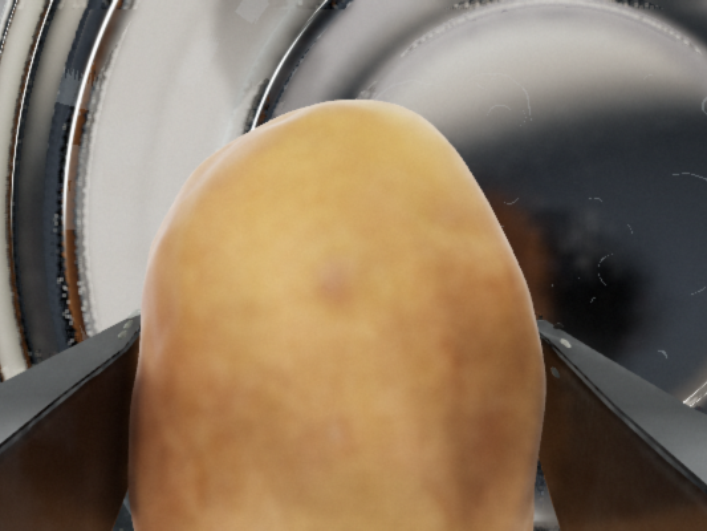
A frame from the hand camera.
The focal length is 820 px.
am i right that the spot at pixel column 358, row 453 is further from camera than the spot at pixel column 553, row 31
Answer yes or no.
=> No.
How far is it from the spot at pixel column 226, row 179 over to the spot at pixel column 358, row 453? Answer in centimeters.
=> 4.0
the depth at the spot at pixel column 272, row 410? Answer in centimeters.
=> 10.0
Estimate depth: the spot at pixel column 523, row 458. Answer in centimeters.
=> 11.0
What's the distance to the spot at pixel column 226, row 179 from the camera position? Answer in centimeters.
=> 11.1
The spot at pixel column 70, row 436 is how far from the camera? Answer in centimeters.
=> 9.9
